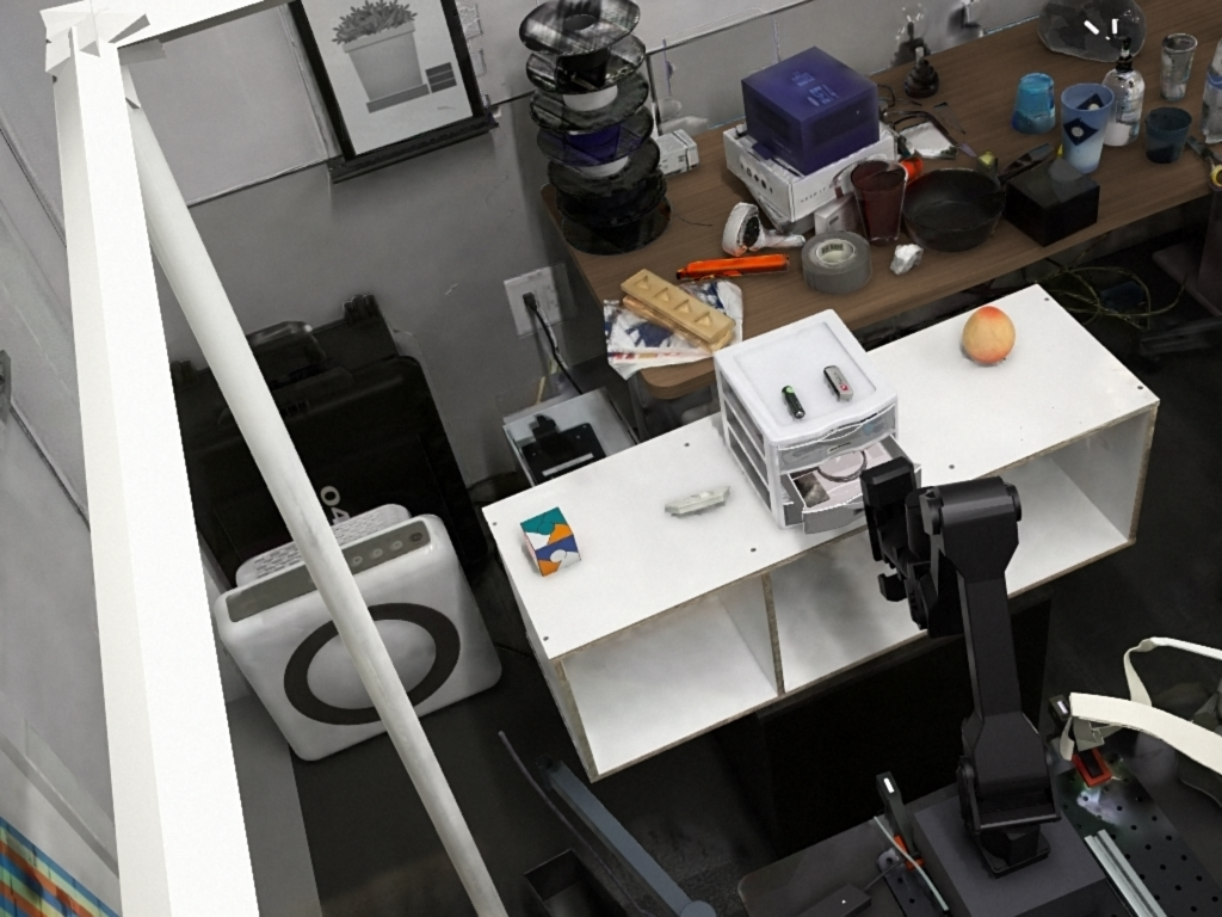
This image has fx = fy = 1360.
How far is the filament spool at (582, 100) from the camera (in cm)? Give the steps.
Real size ≈ 20.2 cm
Opposite edges: (530, 109), (649, 90)
Size in the image = sqrt((649 - 530)^2 + (109 - 90)^2) = 121 px
Depth = focal length * real size / size in the image = 1360 * 20.2 / 121 = 227.0 cm
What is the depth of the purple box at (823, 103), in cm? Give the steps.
Real size ≈ 23.1 cm
Opposite edges: (751, 137), (873, 81)
Size in the image = sqrt((873 - 751)^2 + (137 - 81)^2) = 134 px
Depth = focal length * real size / size in the image = 1360 * 23.1 / 134 = 234.4 cm
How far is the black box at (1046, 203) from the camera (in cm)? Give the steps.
Real size ≈ 15.0 cm
Opposite edges: (1009, 221), (1095, 181)
Size in the image = sqrt((1095 - 1009)^2 + (221 - 181)^2) = 95 px
Depth = focal length * real size / size in the image = 1360 * 15.0 / 95 = 214.7 cm
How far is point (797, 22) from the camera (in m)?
2.578
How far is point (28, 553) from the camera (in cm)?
200.3
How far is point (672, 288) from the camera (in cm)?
226.4
